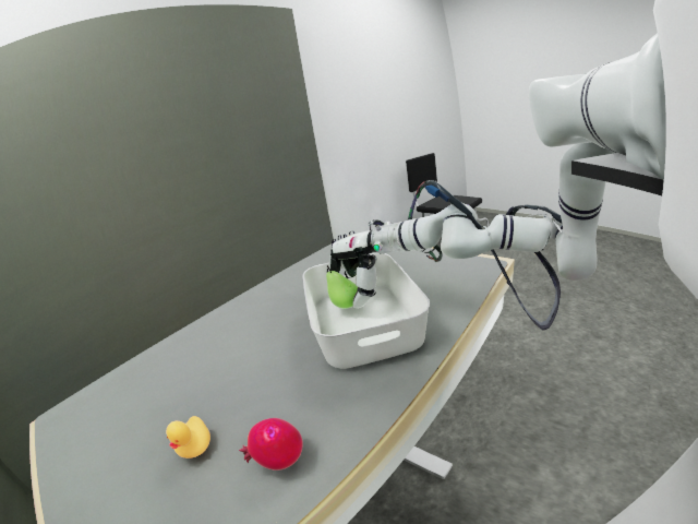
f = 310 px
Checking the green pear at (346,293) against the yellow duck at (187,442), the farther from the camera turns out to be the green pear.
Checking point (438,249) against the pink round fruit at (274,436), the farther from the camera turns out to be point (438,249).
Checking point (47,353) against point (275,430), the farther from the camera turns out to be point (47,353).
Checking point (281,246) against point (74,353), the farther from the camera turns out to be point (281,246).
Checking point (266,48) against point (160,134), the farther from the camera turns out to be point (266,48).
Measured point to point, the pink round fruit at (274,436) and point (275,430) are 0.008 m apart.
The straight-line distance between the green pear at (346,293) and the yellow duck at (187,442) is 0.431 m.
